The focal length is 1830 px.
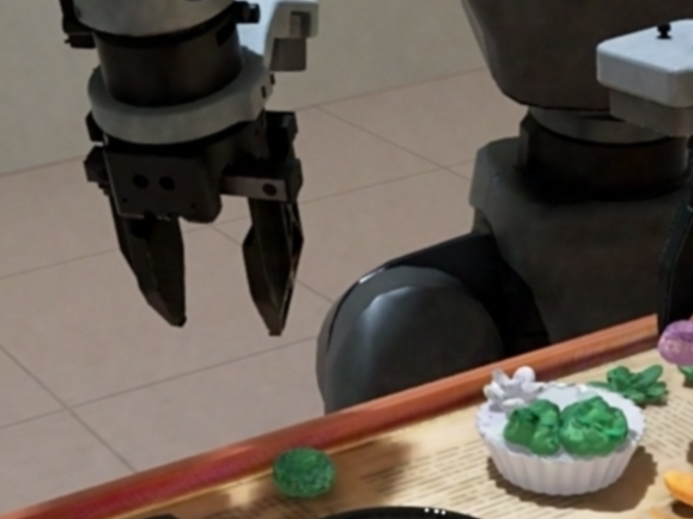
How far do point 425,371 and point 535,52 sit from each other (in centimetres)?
17.3

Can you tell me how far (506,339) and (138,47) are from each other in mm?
436

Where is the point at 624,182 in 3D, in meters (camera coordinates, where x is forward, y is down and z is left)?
(0.963, -0.040, -0.145)

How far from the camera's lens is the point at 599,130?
3.126 feet

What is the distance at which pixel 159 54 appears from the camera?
23.86 inches

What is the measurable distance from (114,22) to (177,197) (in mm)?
68

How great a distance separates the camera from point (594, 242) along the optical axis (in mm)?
961

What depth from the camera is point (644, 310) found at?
98.2 centimetres

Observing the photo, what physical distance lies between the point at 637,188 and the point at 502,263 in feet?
0.27

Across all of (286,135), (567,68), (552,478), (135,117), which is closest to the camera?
(135,117)

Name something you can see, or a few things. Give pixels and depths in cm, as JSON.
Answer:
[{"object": "purple flower", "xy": [686, 345], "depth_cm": 72.8}]

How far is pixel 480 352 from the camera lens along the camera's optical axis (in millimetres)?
953

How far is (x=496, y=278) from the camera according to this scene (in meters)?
1.00

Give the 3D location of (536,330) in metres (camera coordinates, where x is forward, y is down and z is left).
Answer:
(0.989, 0.038, -0.102)

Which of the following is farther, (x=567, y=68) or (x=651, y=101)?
(x=567, y=68)

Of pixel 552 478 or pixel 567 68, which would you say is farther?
pixel 567 68

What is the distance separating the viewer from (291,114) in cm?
66.1

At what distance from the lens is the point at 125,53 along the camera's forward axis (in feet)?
2.00
